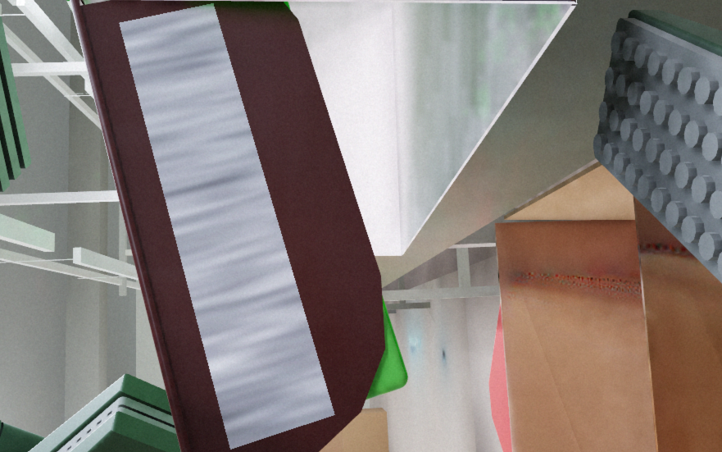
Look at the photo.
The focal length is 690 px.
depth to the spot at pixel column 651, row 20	9.5 cm
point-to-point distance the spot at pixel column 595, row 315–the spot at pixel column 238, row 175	73.7 cm
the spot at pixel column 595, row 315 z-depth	75.1 cm
